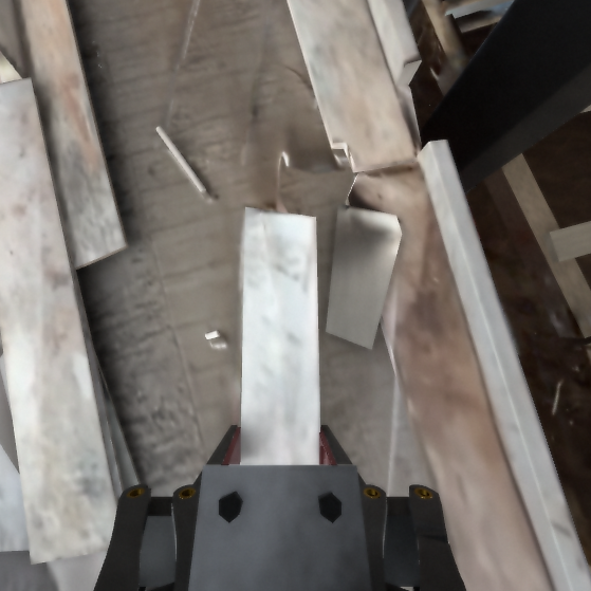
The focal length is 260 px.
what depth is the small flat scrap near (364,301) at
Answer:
20.4 cm, roughly.
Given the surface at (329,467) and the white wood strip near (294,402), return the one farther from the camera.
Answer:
The white wood strip near (294,402) is deeper.
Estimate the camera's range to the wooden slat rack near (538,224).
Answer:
Estimated at 92.4 cm.
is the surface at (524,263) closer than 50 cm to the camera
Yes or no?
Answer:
no
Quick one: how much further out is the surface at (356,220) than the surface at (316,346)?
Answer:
Around 3.9 cm, I think.
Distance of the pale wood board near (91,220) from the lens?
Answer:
Looks like 19.5 cm.
